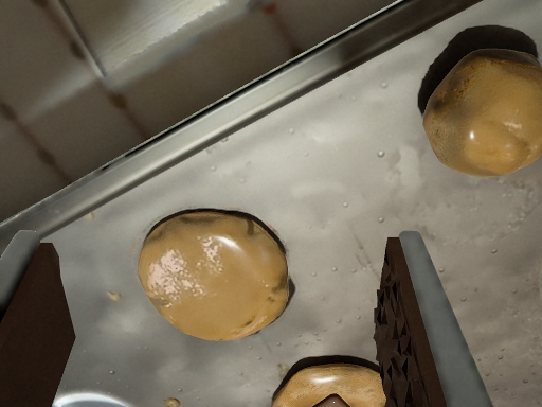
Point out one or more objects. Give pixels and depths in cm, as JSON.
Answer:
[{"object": "dough ball", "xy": [481, 91], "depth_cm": 19.7}, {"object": "plain flat tan dough disc", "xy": [227, 258], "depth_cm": 24.7}]

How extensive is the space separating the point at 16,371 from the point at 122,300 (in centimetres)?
17.2

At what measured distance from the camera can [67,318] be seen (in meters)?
0.119

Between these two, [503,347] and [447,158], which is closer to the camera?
[447,158]

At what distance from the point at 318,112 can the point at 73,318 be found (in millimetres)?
139

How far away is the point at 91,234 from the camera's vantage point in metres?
0.250

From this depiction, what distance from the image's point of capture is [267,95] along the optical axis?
0.174 m

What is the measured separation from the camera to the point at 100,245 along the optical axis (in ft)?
0.829

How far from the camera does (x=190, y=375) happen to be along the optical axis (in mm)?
285

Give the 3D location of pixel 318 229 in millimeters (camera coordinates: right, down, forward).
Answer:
(19, 10, 250)

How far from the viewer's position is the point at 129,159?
0.600 feet

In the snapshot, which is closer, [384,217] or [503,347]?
[384,217]

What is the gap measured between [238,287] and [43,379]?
149 millimetres

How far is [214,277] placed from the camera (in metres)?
0.251

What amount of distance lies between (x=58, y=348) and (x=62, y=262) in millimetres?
149

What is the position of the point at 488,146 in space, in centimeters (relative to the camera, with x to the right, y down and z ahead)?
(7.1, -1.8, 20.1)

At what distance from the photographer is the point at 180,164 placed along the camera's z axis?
0.237 meters

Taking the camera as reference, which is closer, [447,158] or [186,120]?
[186,120]
